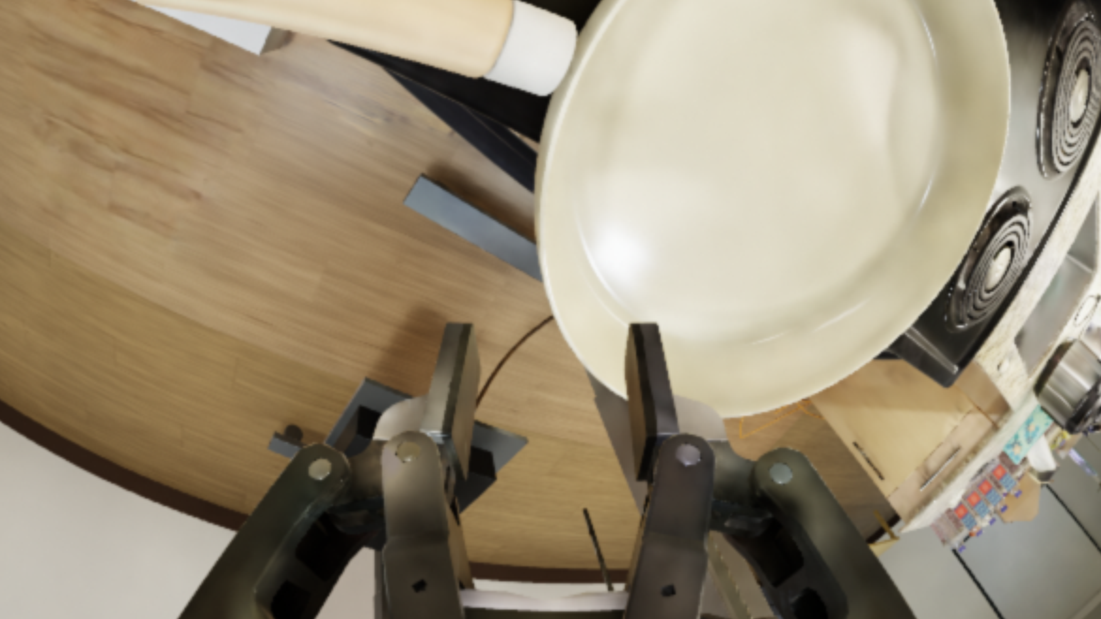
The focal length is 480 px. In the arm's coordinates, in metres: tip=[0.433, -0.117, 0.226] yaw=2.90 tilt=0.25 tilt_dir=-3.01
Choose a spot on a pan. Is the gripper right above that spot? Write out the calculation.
Pan: at (749, 140)
Spot straight below the gripper: (490, 155)
Gap right in the image ≈ 0.120 m
Gap up in the image ≈ 0.027 m
Image right, in the arm's axes = (cos(yaw), sin(yaw)) = (cos(2.90), sin(2.90)) = (-0.971, 0.239)
Image up, in the arm's axes = (-sin(yaw), cos(yaw)) = (-0.239, -0.971)
Move = gap right * image right + gap up * image up = 0.120 * (-0.971, 0.239) + 0.027 * (-0.239, -0.971) = (-0.123, 0.002) m
New position = tip + move = (0.433, -0.117) + (-0.123, 0.002) = (0.310, -0.115) m
Length of the move = sqrt((-0.123)^2 + 0.002^2) = 0.123 m
Lined up (within 0.02 m)? 0.123 >= 0.02, so no
